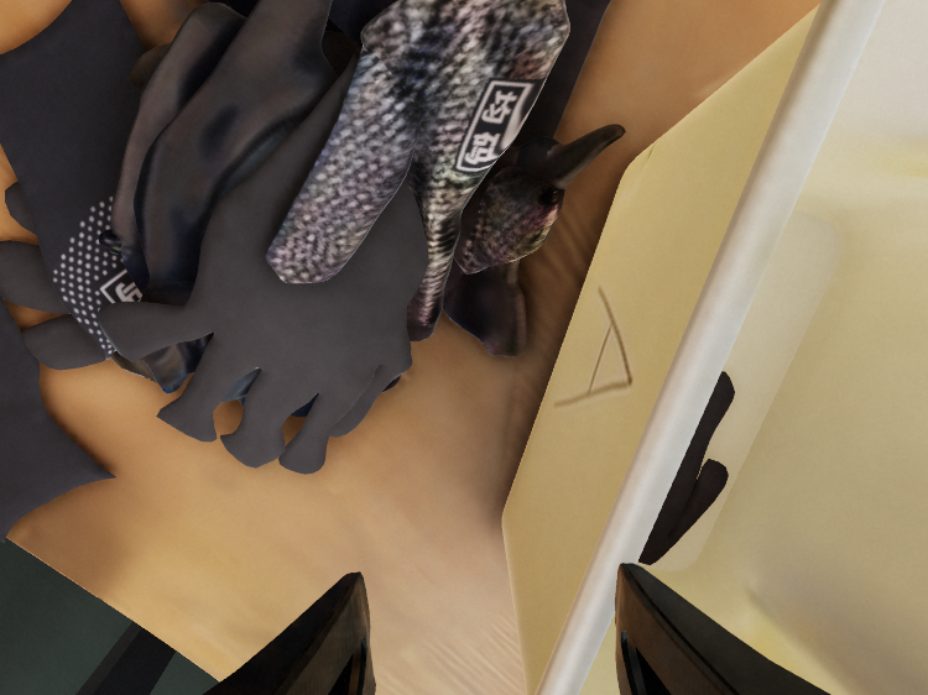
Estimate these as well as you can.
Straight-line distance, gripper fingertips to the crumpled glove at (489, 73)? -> roughly 0.17 meters
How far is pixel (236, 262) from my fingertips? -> roughly 0.15 meters
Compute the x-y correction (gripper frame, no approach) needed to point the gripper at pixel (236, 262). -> left by 0.09 meters; up by 0.05 meters
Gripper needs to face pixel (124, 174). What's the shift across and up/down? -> left by 0.13 meters; up by 0.08 meters
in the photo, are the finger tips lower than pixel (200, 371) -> yes
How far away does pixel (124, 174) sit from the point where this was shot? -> roughly 0.18 meters
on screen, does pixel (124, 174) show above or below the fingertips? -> above
